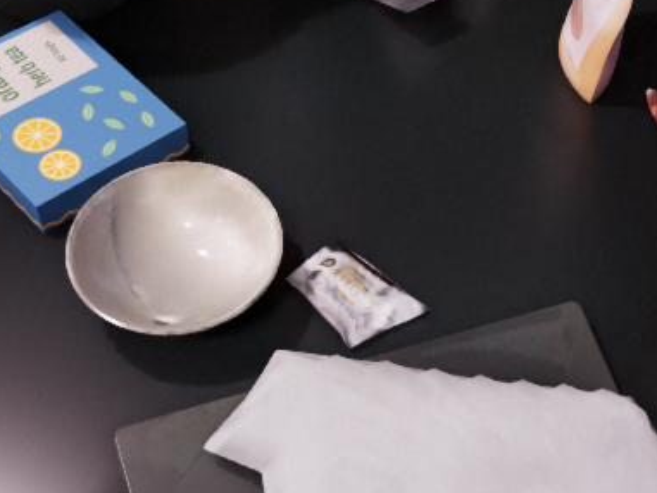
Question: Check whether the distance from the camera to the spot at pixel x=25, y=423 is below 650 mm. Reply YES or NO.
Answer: NO

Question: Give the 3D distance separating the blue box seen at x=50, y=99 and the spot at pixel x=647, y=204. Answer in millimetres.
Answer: Approximately 539 mm

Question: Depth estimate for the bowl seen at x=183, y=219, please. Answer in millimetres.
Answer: Approximately 1103 mm

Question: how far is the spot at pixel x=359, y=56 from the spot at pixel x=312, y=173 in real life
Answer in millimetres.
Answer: Approximately 153 mm

